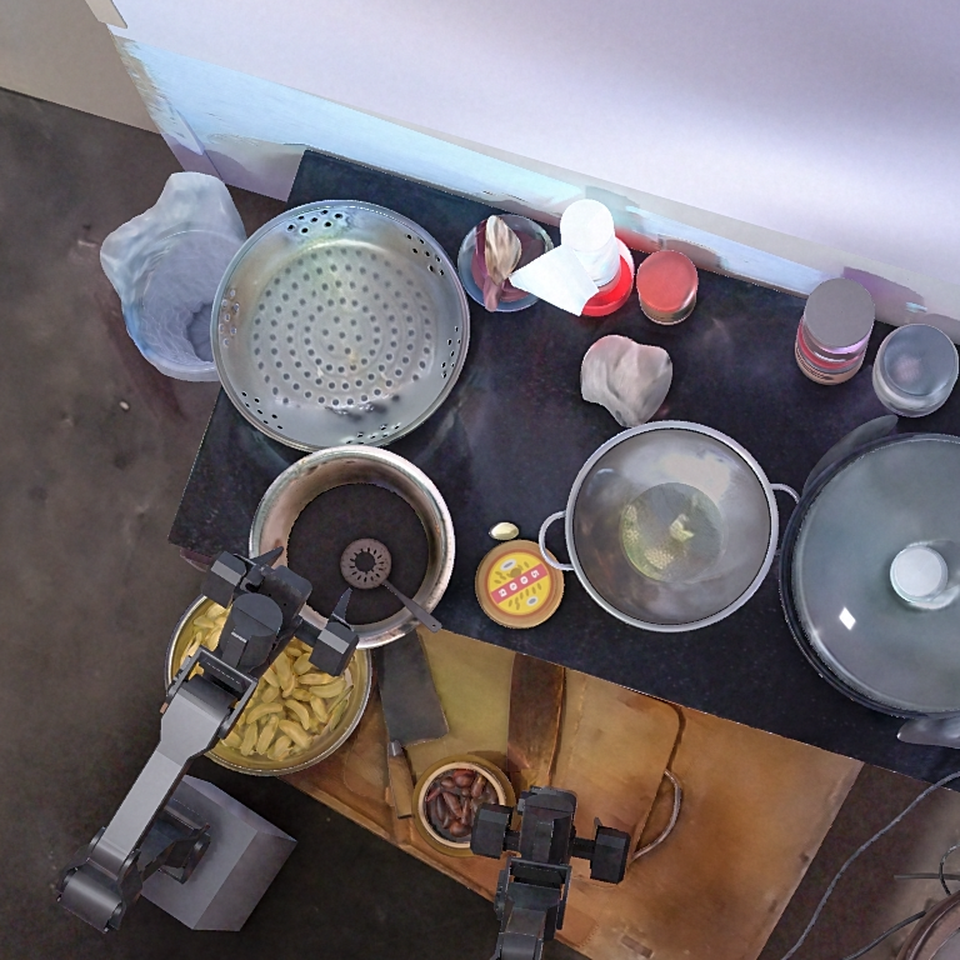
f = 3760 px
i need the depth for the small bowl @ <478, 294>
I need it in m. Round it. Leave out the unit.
4.5

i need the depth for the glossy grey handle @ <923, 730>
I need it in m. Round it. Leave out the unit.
4.4

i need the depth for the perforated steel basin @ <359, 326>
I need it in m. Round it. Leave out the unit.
4.6

